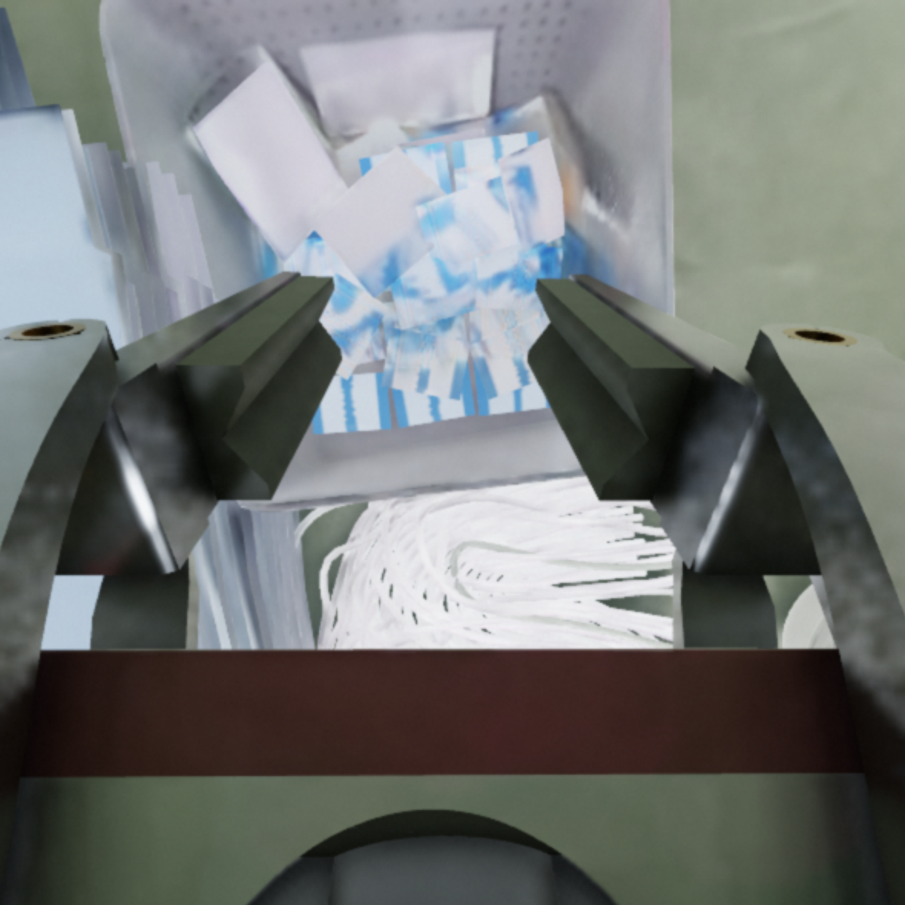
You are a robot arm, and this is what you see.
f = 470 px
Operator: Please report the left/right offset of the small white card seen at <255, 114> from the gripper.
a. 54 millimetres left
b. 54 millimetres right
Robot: a
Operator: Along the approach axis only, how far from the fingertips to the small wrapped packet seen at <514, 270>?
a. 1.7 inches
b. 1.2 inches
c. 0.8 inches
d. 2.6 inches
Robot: d
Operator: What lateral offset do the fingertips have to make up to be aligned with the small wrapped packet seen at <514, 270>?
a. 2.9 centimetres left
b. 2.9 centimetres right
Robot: b
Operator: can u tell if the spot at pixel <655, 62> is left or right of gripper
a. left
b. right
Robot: b
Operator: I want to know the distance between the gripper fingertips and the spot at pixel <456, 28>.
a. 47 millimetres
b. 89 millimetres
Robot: b
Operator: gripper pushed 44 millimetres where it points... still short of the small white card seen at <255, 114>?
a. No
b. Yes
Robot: b
